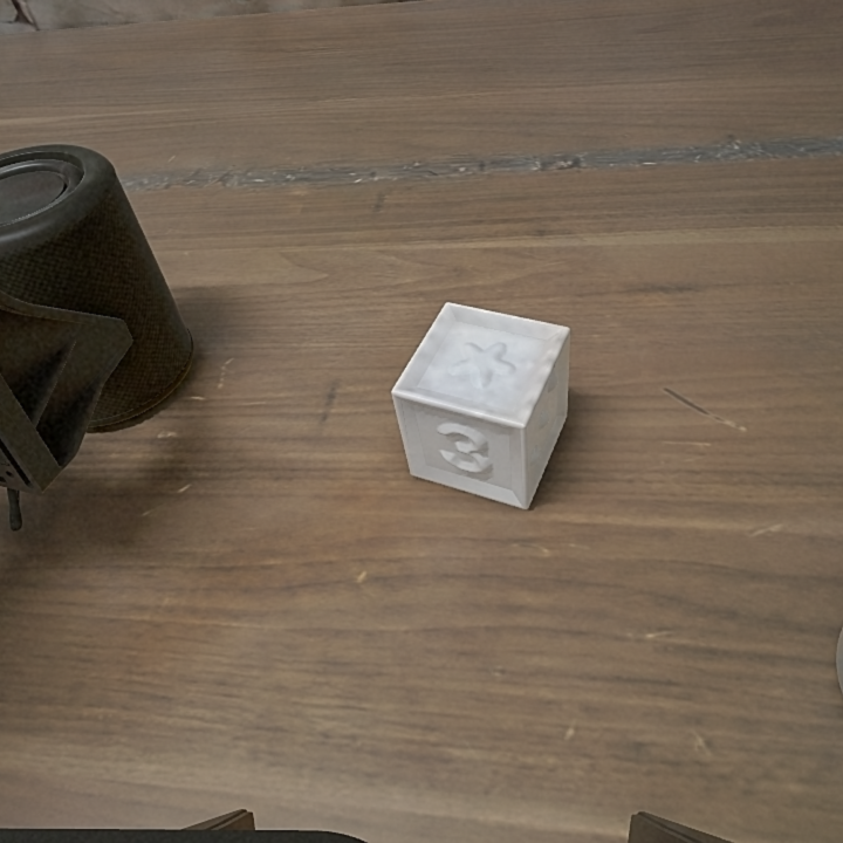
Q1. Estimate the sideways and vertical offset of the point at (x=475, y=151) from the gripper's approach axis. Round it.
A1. Right by 2 centimetres / up by 13 centimetres.

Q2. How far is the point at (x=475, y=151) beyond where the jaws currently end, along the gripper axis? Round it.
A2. 39 centimetres.

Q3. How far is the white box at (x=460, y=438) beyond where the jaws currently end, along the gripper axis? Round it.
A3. 15 centimetres.

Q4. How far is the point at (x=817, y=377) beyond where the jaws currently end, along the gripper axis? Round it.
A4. 20 centimetres.

